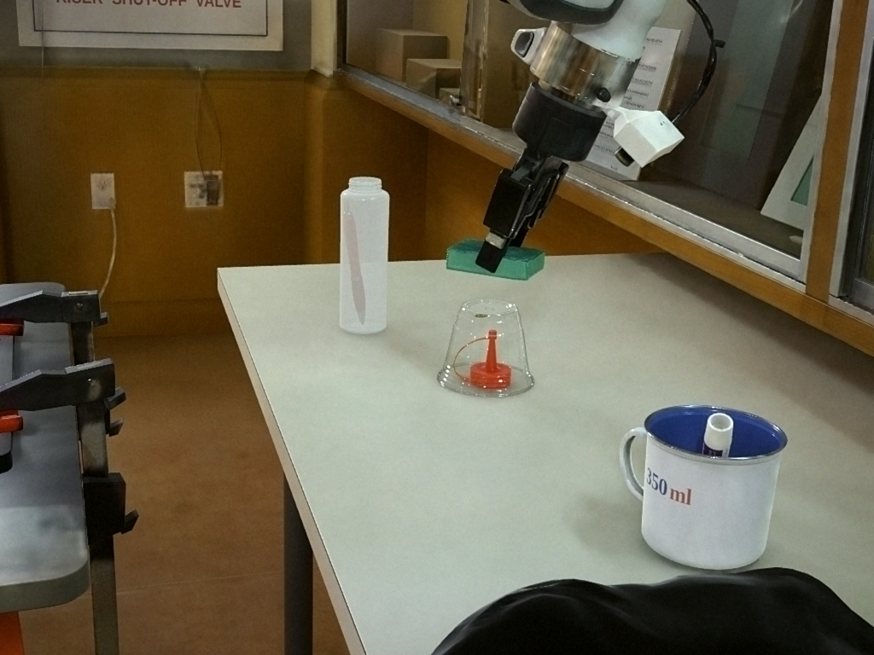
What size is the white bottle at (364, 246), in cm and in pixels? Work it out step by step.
Real span: about 17.2 cm
Edges: (363, 334), (365, 177)
Span in the image = sqrt((365 - 363)^2 + (334 - 177)^2) = 157 px
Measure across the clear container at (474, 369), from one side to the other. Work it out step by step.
Real span: about 7.5 cm
Edges: (448, 348), (525, 348)
Span in the image = 525 - 448 = 77 px
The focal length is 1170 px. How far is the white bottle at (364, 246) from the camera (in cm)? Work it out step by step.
Distance = focal length * real span / span in the image = 1170 * 17.2 / 157 = 128.2 cm
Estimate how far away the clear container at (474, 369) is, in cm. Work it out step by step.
Distance = focal length * real span / span in the image = 1170 * 7.5 / 77 = 114.0 cm
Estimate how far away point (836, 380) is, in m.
1.19
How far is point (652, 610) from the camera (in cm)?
62.1
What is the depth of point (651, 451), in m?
0.81
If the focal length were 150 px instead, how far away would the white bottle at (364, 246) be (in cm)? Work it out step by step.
Distance = focal length * real span / span in the image = 150 * 17.2 / 157 = 16.4 cm
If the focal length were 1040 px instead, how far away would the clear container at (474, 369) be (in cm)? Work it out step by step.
Distance = focal length * real span / span in the image = 1040 * 7.5 / 77 = 101.3 cm
